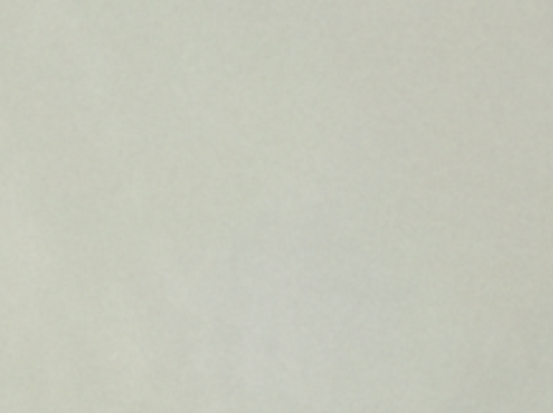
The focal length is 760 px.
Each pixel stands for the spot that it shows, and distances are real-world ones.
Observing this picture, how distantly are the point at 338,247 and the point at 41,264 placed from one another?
58mm

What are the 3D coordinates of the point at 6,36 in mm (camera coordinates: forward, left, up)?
(154, 53, 33)

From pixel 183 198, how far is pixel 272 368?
0.038 metres

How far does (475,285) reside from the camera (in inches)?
5.86

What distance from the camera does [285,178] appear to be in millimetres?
151

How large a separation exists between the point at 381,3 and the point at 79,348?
0.090 meters

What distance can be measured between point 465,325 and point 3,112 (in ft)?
0.328

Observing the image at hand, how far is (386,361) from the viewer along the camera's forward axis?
0.487 ft

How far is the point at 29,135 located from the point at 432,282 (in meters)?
0.085

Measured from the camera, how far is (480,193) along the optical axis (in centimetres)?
15.0

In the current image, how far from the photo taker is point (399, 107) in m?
0.151

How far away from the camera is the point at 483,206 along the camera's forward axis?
0.150 m

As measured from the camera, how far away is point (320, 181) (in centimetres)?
15.1

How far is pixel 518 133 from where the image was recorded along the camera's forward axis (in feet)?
0.494

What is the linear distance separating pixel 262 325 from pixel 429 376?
0.113ft

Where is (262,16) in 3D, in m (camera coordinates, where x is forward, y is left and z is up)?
(0.153, 0.003, 0.037)

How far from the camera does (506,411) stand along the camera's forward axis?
14.7 centimetres

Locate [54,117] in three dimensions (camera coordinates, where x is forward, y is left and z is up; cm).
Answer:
(15.3, 4.4, 1.7)
